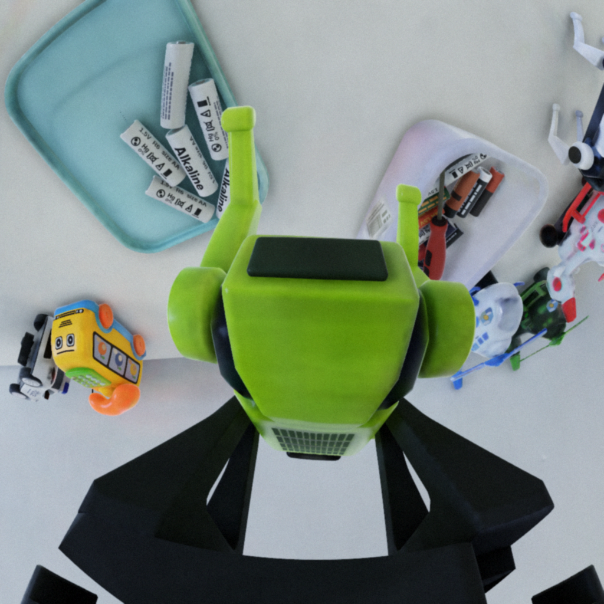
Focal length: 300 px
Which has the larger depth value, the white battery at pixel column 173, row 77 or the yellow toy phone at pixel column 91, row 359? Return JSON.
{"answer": "yellow toy phone"}
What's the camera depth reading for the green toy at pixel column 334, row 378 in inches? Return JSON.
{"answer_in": 1.7}
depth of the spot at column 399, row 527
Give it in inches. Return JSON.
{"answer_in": 2.9}
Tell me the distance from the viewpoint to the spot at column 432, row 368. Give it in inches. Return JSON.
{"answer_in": 2.2}
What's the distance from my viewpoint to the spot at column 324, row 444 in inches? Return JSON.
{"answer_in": 3.3}
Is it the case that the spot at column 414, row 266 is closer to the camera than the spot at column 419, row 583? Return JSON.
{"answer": false}
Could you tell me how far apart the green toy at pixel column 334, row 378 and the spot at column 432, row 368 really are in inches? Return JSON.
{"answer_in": 1.0}
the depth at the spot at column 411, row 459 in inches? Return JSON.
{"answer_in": 2.6}
